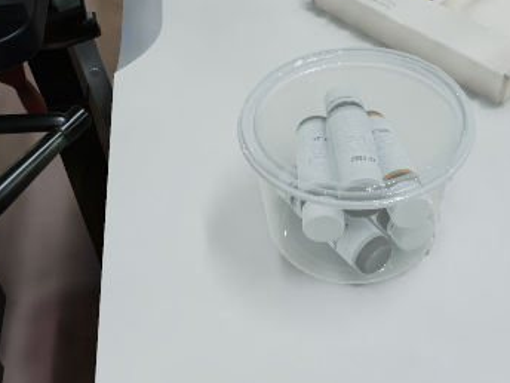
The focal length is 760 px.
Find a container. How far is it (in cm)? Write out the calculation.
Location: (310, 241)
Edge pixels: (270, 228), (437, 231)
Size in pixels = √((437 − 270)² + (231 − 228)²) = 167 px
Actual size ≈ 9.0 cm
Distance = focal length × actual size ÷ size in pixels = 760 × 9.0 ÷ 167 = 41.0 cm
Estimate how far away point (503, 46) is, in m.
0.502
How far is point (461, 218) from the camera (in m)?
0.443
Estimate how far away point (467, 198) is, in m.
0.453
